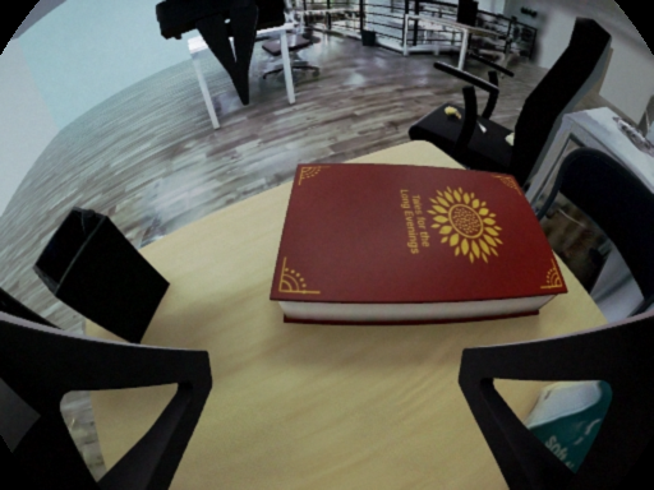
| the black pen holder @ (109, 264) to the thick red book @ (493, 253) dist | 13.9 in |
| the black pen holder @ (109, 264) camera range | 7.1 in |
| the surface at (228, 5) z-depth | 4.6 in |
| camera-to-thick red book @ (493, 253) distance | 8.1 in |
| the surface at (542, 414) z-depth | 5.2 in |
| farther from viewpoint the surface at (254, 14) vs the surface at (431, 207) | the surface at (431, 207) |
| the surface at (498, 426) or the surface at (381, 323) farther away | the surface at (381, 323) |
